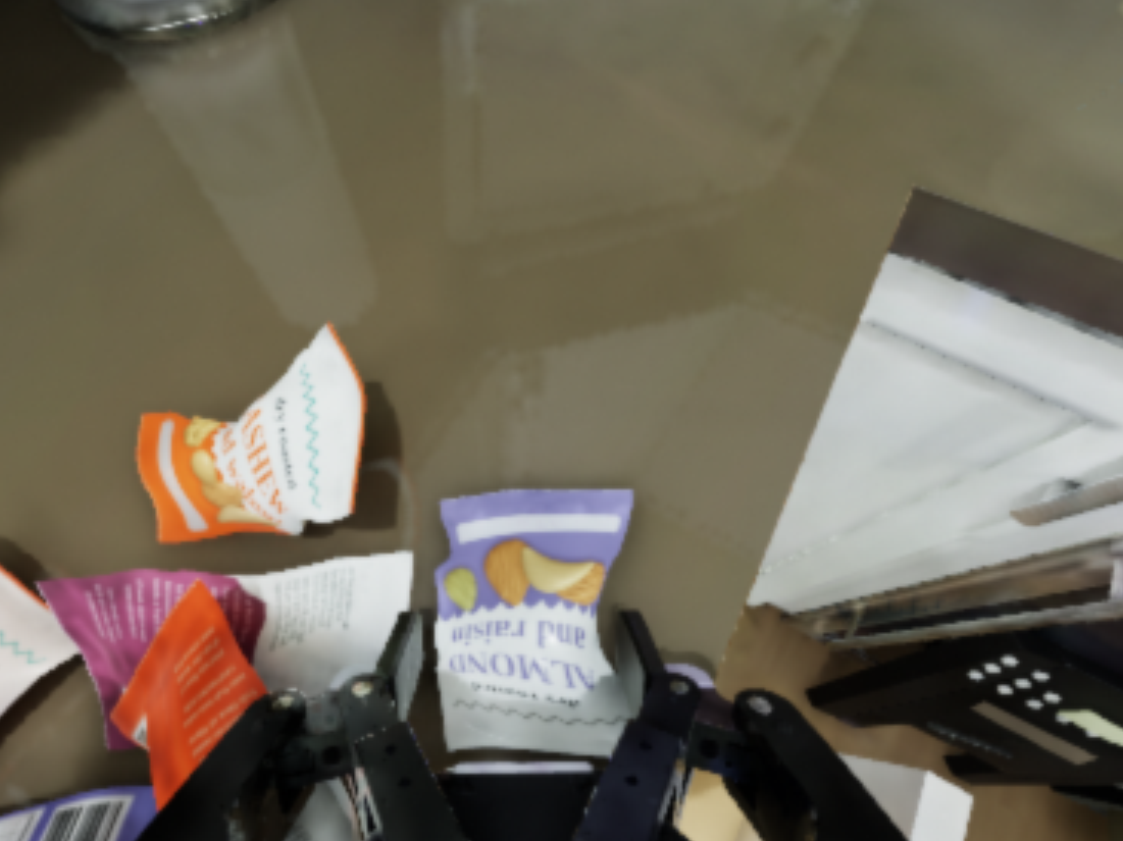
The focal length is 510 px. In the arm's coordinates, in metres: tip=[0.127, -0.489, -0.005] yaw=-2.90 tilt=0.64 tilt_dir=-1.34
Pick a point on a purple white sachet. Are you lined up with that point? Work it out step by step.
Purple white sachet: at (537, 555)
Spot straight below the gripper: (518, 626)
Error right in the image ≈ 0.006 m
Error up in the image ≈ 0.023 m
Image right, in the arm's axes = (cos(yaw), sin(yaw)) = (cos(-2.90), sin(-2.90)) = (-0.971, -0.239)
Image up, in the arm's axes = (-sin(yaw), cos(yaw)) = (0.239, -0.971)
Move = error right × image right + error up × image up = 0.006 × (-0.971, -0.239) + 0.023 × (0.239, -0.971) = (0.000, -0.024) m
New position = tip + move = (0.127, -0.489) + (0.000, -0.024) = (0.127, -0.513) m
Length of the move = √(0.000² + (-0.024)²) = 0.024 m
Lined up (within 0.02 m)? 0.024 ≥ 0.02, so no
